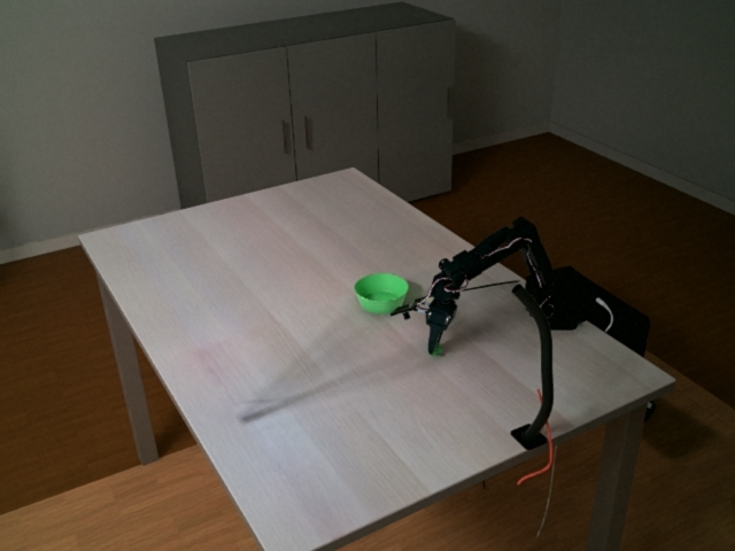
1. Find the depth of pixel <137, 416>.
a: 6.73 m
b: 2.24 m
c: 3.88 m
b: 2.24 m
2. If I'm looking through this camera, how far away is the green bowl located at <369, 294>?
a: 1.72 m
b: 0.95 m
a: 1.72 m
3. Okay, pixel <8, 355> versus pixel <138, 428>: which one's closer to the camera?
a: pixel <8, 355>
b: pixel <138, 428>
b: pixel <138, 428>
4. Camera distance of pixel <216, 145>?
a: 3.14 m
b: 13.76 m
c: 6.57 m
a: 3.14 m
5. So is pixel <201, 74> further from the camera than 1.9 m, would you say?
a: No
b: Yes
b: Yes
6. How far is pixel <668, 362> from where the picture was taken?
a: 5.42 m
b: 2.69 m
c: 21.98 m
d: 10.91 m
b: 2.69 m
